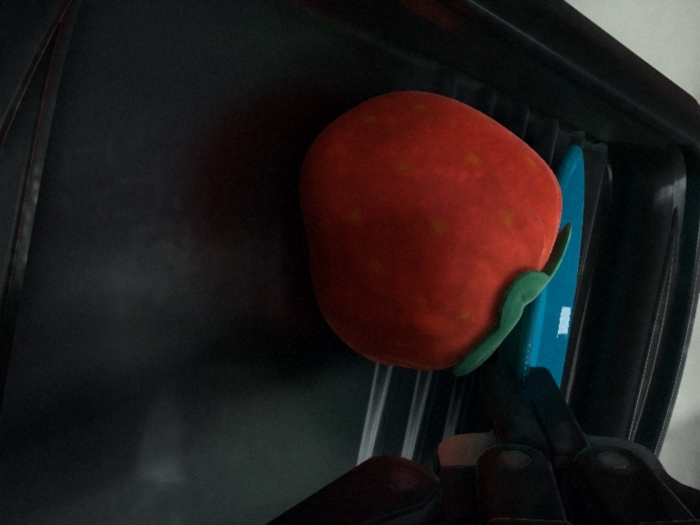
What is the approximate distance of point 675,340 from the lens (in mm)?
257

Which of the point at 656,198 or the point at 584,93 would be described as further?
the point at 656,198

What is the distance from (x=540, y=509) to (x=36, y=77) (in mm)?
87

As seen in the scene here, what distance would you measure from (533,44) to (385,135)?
41mm

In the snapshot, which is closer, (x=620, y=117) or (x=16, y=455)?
(x=16, y=455)

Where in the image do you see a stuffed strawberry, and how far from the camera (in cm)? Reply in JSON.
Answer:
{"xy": [406, 290], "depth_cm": 13.6}

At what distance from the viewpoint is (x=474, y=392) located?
22.2cm

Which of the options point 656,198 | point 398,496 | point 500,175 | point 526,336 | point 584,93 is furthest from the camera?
point 656,198

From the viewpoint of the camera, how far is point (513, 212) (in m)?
0.14

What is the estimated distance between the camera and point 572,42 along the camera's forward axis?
16.8 cm

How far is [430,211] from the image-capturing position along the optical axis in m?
0.13

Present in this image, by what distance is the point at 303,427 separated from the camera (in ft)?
0.56

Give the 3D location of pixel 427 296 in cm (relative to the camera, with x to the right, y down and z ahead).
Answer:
(1.3, 0.6, 13.5)

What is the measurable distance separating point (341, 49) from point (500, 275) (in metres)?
0.06

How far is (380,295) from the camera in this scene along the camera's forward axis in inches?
5.45

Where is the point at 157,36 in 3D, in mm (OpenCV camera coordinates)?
(-31, -37, 128)

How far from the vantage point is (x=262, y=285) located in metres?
0.15

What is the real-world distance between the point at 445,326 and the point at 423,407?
0.07m
